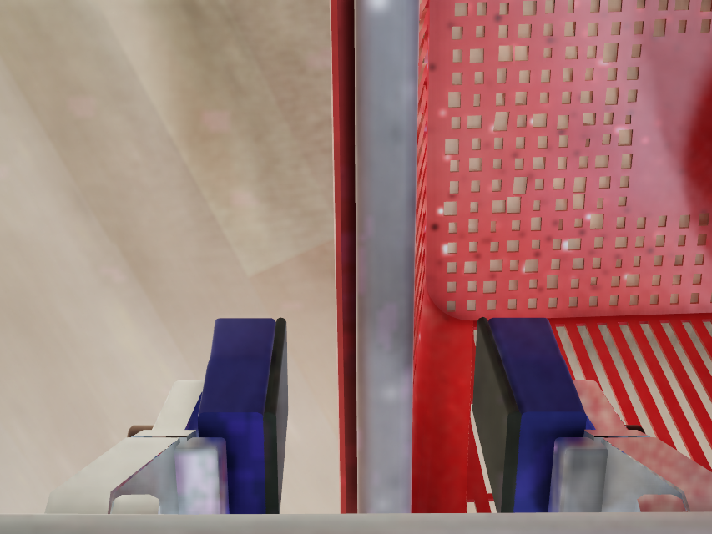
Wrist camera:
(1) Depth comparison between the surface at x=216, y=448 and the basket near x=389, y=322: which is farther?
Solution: The basket near x=389, y=322.
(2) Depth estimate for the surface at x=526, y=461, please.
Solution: About 14.7 centimeters.
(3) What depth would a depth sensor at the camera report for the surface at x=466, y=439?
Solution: About 29.7 centimeters.
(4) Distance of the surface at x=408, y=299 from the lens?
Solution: About 17.9 centimeters.
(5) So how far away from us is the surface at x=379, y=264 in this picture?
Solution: About 17.6 centimeters.
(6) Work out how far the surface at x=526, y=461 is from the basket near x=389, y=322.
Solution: About 4.2 centimeters.
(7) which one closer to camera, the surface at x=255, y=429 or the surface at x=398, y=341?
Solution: The surface at x=255, y=429.
